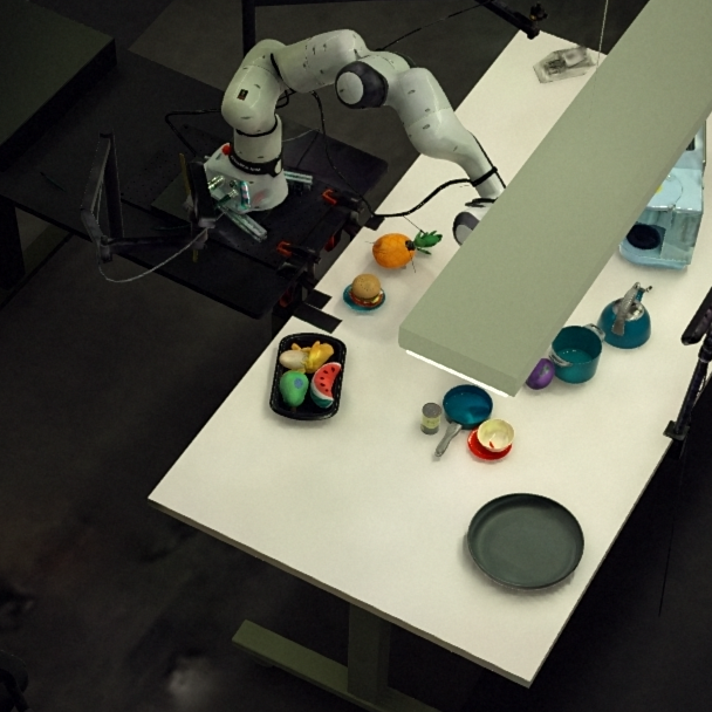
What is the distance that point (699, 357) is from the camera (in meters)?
4.067

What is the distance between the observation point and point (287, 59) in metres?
4.253

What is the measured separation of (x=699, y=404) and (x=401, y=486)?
1450 millimetres

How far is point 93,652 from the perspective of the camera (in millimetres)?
4774

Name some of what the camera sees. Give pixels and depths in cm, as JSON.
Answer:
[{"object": "teal kettle", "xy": [634, 339], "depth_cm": 442.5}, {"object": "small plastic packet", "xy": [573, 67], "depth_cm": 508.4}, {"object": "orange plush fruit", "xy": [390, 247], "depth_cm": 453.6}, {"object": "teal pan", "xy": [458, 412], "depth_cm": 430.9}, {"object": "green plush", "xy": [298, 389], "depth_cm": 427.9}, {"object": "dark grey pan", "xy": [499, 540], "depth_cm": 407.9}]

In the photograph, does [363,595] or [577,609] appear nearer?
[363,595]

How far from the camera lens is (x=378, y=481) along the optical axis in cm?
418.1

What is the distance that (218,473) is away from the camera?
4.186 m

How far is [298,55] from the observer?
4.233 metres

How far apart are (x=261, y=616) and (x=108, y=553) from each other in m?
0.442

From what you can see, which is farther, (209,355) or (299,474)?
(209,355)

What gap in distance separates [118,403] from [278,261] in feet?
3.148

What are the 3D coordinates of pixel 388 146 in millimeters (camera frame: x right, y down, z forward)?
(100, -648, 5989)

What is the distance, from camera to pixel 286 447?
423.6 centimetres

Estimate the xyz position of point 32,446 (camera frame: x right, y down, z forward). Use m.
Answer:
(-0.870, 0.244, 5.191)

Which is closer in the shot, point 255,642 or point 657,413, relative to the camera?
point 657,413

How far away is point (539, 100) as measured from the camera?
16.407 feet

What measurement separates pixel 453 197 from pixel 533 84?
47.7 centimetres
